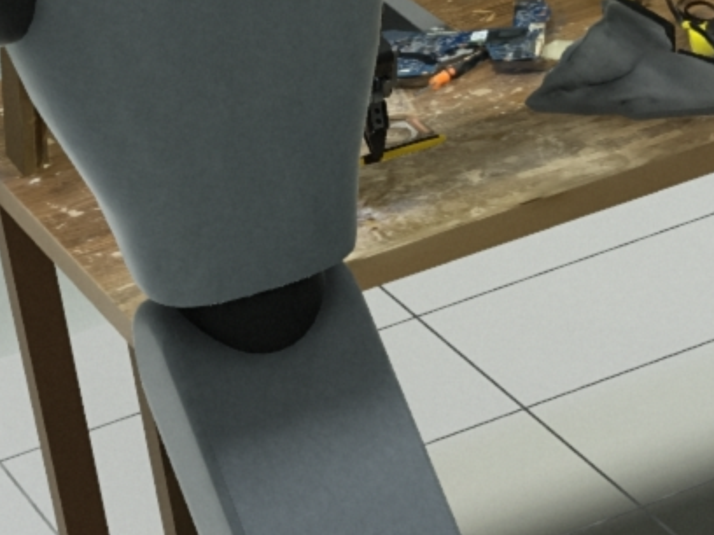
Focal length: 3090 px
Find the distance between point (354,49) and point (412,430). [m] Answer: 0.3 meters
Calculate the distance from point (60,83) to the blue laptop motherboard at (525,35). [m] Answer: 0.9 meters
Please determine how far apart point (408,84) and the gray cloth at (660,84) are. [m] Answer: 0.3 meters
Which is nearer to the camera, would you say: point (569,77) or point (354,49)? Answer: point (354,49)
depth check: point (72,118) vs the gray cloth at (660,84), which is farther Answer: the gray cloth at (660,84)
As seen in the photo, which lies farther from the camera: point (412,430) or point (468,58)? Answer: point (468,58)
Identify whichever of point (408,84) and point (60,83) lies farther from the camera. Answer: point (408,84)
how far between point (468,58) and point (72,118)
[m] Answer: 0.8 meters
